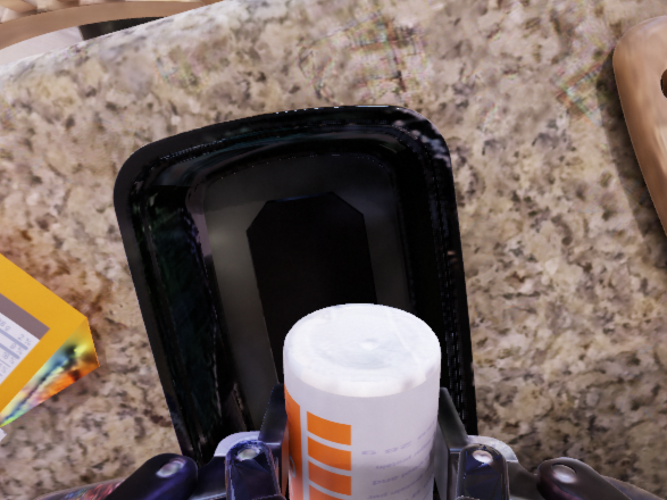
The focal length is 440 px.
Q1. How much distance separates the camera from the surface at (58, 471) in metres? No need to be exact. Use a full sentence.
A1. The surface at (58, 471) lies at roughly 0.29 meters from the camera.

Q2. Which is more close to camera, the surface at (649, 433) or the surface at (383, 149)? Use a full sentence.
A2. In this photo, of the surface at (649, 433) and the surface at (383, 149), the one closer to the camera is the surface at (383, 149).

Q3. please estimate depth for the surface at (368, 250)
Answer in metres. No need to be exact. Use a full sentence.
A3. The surface at (368, 250) is at a depth of 0.23 meters.

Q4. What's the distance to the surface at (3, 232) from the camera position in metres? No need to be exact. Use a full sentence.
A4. Seen from the camera, the surface at (3, 232) lies at a depth of 0.24 meters.

